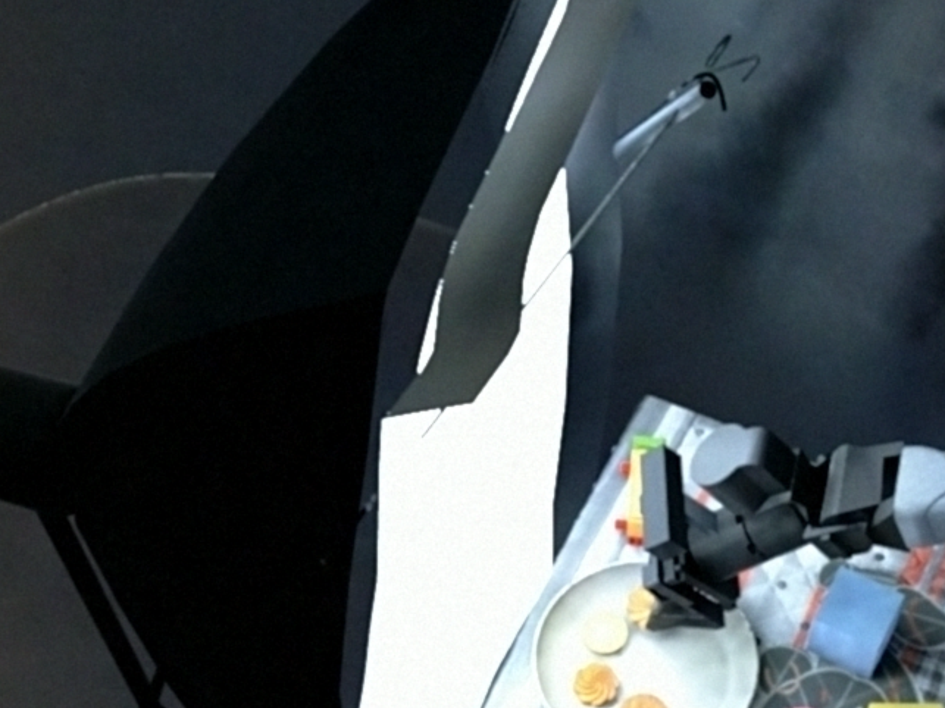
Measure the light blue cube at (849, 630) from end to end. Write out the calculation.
Actual size ≈ 8.1 cm
Opposite edges: (834, 662), (874, 581)
Size in the image = √((874 − 834)² + (662 − 581)²) = 90 px
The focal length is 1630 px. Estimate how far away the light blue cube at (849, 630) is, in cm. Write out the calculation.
Depth = focal length × actual size / size in the image = 1630 × 8.1 / 90 = 146.7 cm
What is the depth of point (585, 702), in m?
1.41
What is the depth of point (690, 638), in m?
1.46
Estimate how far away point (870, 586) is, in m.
1.42
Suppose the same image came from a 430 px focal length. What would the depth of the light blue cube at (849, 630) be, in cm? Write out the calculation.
Depth = focal length × actual size / size in the image = 430 × 8.1 / 90 = 38.7 cm
